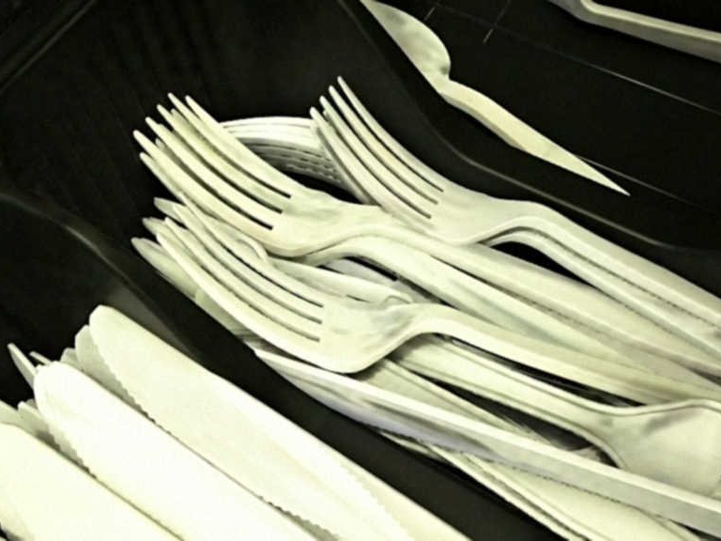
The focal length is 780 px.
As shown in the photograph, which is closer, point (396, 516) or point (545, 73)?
point (396, 516)

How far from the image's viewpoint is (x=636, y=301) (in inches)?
7.61

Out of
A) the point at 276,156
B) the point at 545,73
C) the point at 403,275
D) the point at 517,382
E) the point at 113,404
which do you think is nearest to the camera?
the point at 113,404

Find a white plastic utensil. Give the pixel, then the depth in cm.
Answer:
(575, 469), 14.2 cm

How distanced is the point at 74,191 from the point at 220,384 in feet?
0.21

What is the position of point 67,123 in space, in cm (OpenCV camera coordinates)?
(-6.6, -3.3, 17.2)

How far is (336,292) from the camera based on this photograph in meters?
0.18

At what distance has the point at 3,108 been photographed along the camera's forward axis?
154 mm

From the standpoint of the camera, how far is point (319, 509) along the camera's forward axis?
151mm

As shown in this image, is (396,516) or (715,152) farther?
(715,152)

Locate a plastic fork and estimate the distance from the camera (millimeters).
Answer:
(450, 223), 197 millimeters

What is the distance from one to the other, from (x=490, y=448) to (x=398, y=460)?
0.076 feet

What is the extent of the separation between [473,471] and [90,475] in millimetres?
76

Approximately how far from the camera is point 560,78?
25.7cm

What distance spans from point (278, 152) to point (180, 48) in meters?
0.04

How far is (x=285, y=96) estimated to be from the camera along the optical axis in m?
0.22

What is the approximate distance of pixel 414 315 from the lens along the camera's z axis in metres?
0.17

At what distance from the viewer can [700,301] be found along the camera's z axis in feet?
0.63

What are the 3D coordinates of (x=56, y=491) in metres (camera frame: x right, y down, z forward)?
(-0.056, 0.041, 0.141)
